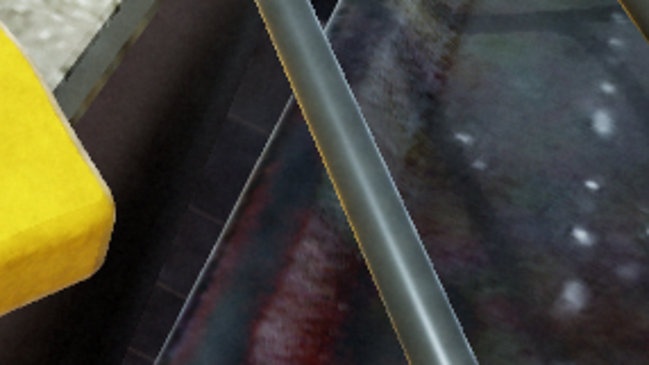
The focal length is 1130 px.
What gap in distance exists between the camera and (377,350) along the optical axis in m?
0.231

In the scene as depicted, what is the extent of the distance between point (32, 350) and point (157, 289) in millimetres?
533

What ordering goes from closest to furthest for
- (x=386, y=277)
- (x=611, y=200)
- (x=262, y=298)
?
1. (x=386, y=277)
2. (x=262, y=298)
3. (x=611, y=200)

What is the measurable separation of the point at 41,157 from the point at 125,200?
258mm

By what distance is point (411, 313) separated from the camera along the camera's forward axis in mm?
111

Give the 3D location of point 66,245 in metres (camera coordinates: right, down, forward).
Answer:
(-0.038, 0.009, 0.164)

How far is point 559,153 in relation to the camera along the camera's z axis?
286 mm

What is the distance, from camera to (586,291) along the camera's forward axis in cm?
26.0

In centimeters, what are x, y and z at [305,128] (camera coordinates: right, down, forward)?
(-0.4, -1.2, 24.0)

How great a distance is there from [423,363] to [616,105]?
8.29 inches

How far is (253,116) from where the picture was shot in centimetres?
74.1

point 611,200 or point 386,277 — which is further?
point 611,200

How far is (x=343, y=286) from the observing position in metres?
0.233

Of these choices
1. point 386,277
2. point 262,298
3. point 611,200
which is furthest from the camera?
point 611,200

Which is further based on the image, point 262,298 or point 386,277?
point 262,298

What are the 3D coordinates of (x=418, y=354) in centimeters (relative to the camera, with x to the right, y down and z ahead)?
(0.9, 1.6, 10.9)

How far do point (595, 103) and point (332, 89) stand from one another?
0.191 metres

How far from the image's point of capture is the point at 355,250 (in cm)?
23.9

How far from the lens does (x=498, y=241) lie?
0.261m

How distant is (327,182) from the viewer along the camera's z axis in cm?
23.3

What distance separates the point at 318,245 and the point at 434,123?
0.064 m

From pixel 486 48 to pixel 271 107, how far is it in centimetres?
43.5

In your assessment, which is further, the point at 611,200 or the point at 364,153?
the point at 611,200
